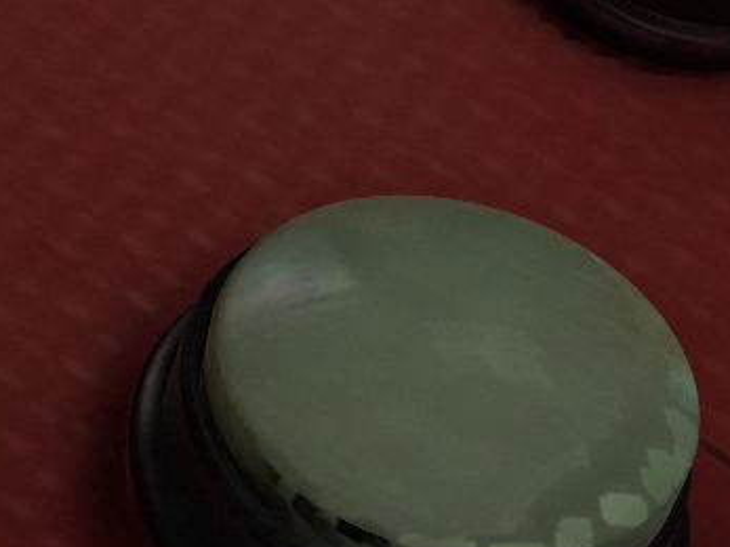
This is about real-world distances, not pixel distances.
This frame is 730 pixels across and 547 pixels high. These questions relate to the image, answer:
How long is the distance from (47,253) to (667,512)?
0.364 ft

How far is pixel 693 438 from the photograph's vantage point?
0.868 ft

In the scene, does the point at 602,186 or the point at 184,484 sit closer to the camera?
the point at 184,484

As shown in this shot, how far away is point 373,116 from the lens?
0.339 meters

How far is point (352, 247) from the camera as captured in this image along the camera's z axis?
273 millimetres

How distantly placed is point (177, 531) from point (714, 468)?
0.349 ft

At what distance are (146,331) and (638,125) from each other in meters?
0.110

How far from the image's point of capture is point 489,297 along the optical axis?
26.6 cm

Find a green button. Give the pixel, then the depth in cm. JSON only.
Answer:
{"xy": [316, 505], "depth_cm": 24.4}

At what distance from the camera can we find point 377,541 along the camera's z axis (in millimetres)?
242

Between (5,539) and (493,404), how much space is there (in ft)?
0.261

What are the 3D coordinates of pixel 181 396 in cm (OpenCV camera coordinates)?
(-2.6, 1.7, 26.3)

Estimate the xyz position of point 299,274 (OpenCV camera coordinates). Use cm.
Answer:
(-0.9, 0.0, 26.8)

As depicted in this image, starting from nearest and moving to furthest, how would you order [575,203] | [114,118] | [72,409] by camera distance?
[72,409], [114,118], [575,203]

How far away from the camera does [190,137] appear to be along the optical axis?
12.78 inches

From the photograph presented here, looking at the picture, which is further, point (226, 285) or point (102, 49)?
point (102, 49)

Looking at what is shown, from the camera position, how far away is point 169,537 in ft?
0.863

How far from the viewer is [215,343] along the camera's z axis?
0.856 ft
